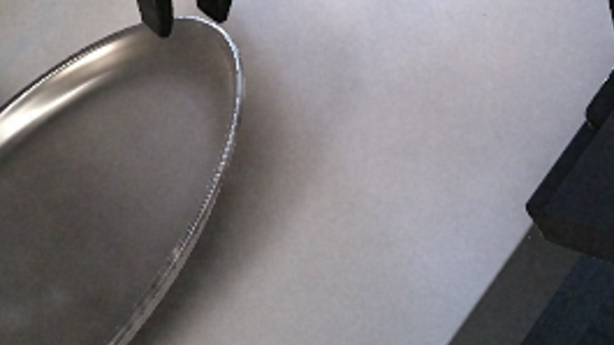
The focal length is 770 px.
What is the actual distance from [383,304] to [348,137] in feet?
0.24

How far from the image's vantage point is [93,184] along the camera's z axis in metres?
0.35

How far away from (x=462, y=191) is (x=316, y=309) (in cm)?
5.4

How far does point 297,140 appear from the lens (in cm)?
28.5

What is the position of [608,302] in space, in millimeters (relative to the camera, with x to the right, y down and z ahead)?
(386, 166, 1033)

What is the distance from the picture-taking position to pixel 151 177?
323 millimetres

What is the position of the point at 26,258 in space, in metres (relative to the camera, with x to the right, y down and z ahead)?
(-0.125, 0.038, 0.338)

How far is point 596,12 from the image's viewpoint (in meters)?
0.24

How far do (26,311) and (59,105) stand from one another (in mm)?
152

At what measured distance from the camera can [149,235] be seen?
0.29 m

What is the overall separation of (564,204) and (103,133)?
0.858 feet

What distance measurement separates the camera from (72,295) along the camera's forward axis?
29.7 centimetres

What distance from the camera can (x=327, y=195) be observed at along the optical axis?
0.25 m

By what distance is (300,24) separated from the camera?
34.2 cm

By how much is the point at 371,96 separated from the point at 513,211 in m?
0.08

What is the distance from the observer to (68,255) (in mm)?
319

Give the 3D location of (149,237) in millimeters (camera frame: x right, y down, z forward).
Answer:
(-61, 25, 294)

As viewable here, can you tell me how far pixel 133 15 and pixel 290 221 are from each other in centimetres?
26.3
